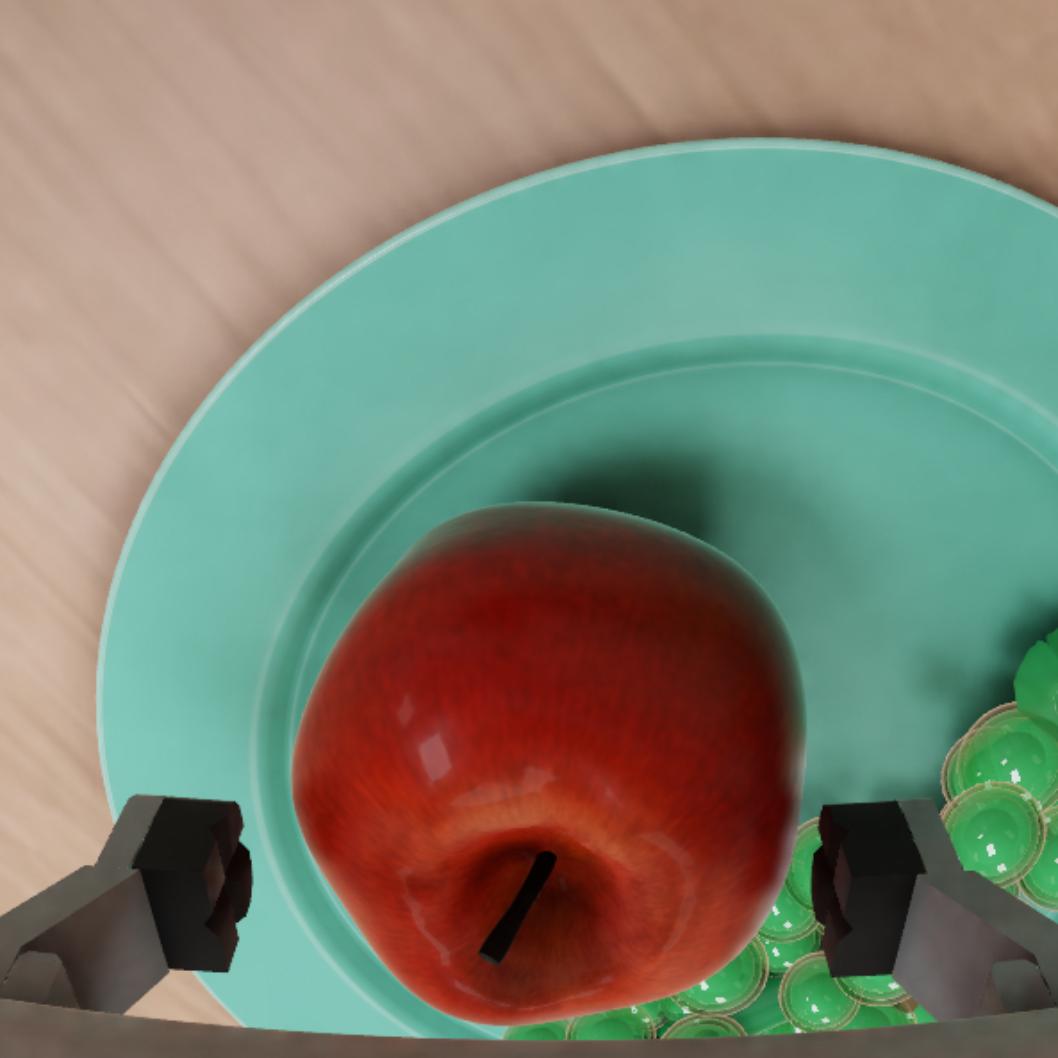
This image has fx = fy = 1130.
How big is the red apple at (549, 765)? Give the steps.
True span ≈ 6.6 cm
Edges: (549, 501), (549, 1021)
Apparent span = 1021 − 501 = 520 px
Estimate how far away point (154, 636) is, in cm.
18.7
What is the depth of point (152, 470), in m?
0.189
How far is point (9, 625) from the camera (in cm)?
20.2
